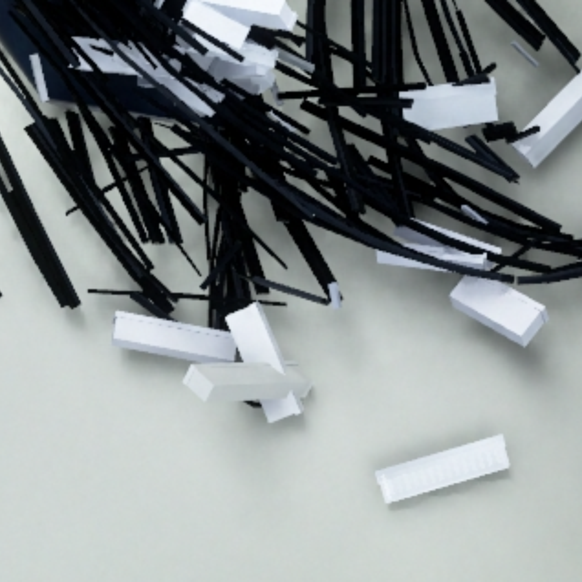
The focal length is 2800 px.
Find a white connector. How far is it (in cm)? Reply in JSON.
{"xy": [434, 465], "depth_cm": 65.6}
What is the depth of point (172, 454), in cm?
66.2
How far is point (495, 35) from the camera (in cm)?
67.1
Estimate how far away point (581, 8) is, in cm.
67.1
